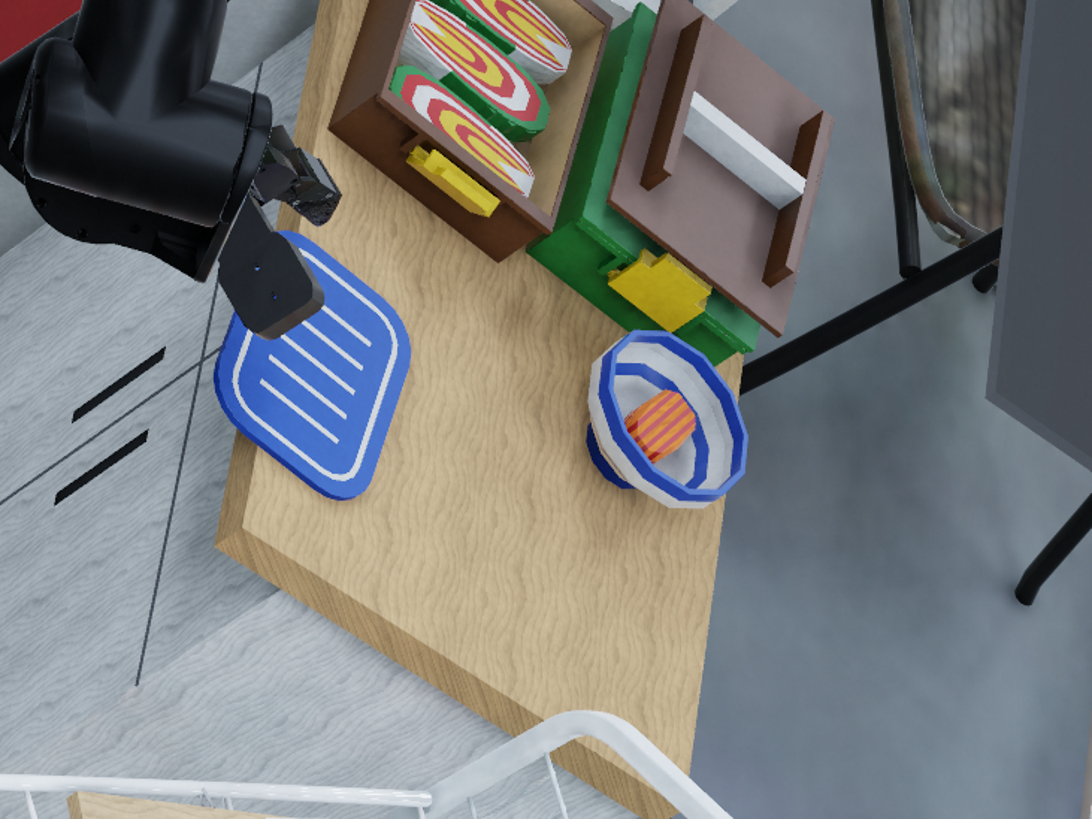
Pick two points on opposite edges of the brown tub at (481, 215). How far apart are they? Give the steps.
Actual size ≈ 16.2 cm
Opposite edges: (360, 29), (588, 103)
Apparent size = sqrt((588 - 360)^2 + (103 - 29)^2) = 240 px
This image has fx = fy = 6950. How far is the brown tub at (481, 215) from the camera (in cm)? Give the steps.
Distance from the camera = focal length * actual size / apparent size = 6950 * 16.2 / 240 = 469.1 cm
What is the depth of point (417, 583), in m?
4.283
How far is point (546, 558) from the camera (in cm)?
437.1
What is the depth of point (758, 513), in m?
6.019
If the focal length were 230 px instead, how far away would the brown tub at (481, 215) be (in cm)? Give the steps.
Distance from the camera = focal length * actual size / apparent size = 230 * 16.2 / 240 = 15.5 cm
